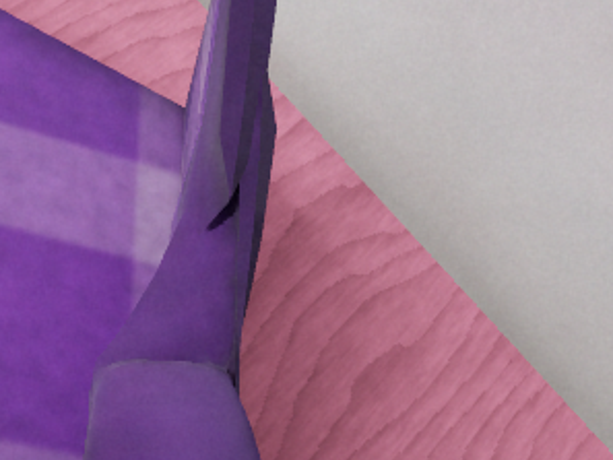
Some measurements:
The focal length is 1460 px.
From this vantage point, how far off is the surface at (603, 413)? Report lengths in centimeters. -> ~25.9 cm
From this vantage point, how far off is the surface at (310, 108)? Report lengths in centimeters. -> ~24.9 cm
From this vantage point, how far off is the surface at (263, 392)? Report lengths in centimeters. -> ~18.8 cm
